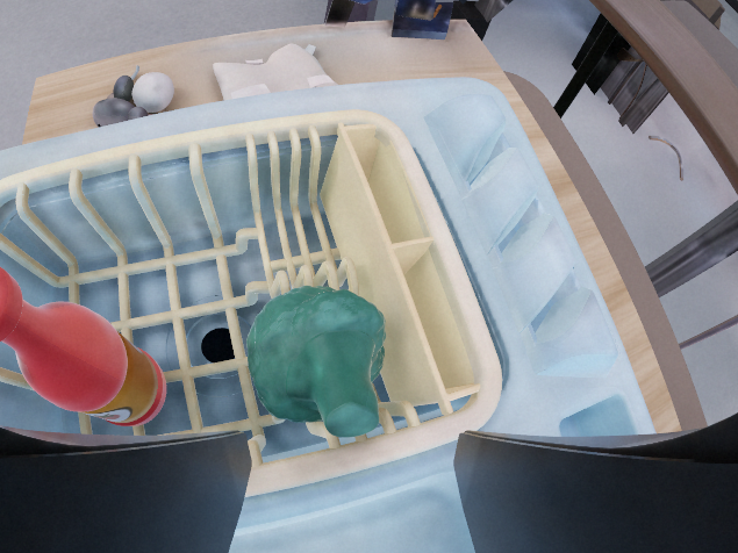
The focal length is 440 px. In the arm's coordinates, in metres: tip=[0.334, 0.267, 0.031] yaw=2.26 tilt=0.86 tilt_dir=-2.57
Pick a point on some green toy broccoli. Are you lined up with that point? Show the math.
Green toy broccoli: pixel (302, 375)
Going straight down, the gripper lands at: (341, 451)
Offset right in the image ≈ -0.012 m
Offset up in the image ≈ 0.023 m
Image right, in the arm's axes = (cos(yaw), sin(yaw)) = (cos(2.26), sin(2.26)) = (-0.636, 0.772)
Image up, in the arm's axes = (-sin(yaw), cos(yaw)) = (-0.772, -0.636)
Move = offset right × image right + offset up × image up = -0.012 × (-0.636, 0.772) + 0.023 × (-0.772, -0.636) = (-0.010, -0.024) m
New position = tip + move = (0.334, 0.267) + (-0.010, -0.024) = (0.324, 0.243) m
Length of the move = √((-0.010)² + (-0.024)²) = 0.026 m
Lined up (within 0.02 m)? 0.026 ≥ 0.02, so no
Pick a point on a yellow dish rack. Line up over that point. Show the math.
Yellow dish rack: pixel (388, 265)
Going straight down, the gripper lands at: (341, 451)
Offset right in the image ≈ 0.016 m
Offset up in the image ≈ 0.062 m
Image right, in the arm's axes = (cos(yaw), sin(yaw)) = (cos(2.26), sin(2.26)) = (-0.636, 0.772)
Image up, in the arm's axes = (-sin(yaw), cos(yaw)) = (-0.772, -0.636)
Move = offset right × image right + offset up × image up = 0.016 × (-0.636, 0.772) + 0.062 × (-0.772, -0.636) = (-0.058, -0.027) m
New position = tip + move = (0.334, 0.267) + (-0.058, -0.027) = (0.276, 0.240) m
Length of the move = √((-0.058)² + (-0.027)²) = 0.064 m
Lined up before moving (within 0.02 m)? 0.064 ≥ 0.02, so no
